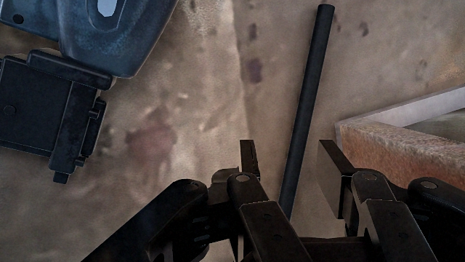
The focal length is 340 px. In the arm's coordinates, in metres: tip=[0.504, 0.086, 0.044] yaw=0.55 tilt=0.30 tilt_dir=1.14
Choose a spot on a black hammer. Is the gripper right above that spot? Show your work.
Black hammer: pixel (319, 38)
Spot straight below the gripper: (225, 118)
Error right in the image ≈ 0.078 m
Error up in the image ≈ 0.066 m
Image right, in the arm's axes = (cos(yaw), sin(yaw)) = (cos(0.55), sin(0.55)) = (0.853, 0.523)
Image up, in the arm's axes = (-sin(yaw), cos(yaw)) = (-0.523, 0.853)
Move = error right · image right + error up · image up = 0.078 · (0.853, 0.523) + 0.066 · (-0.523, 0.853) = (0.032, 0.097) m
New position = tip + move = (0.504, 0.086) + (0.032, 0.097) = (0.536, 0.183) m
Length of the move = √(0.032² + 0.097²) = 0.102 m
Lined up (within 0.02 m)? 0.102 ≥ 0.02, so no
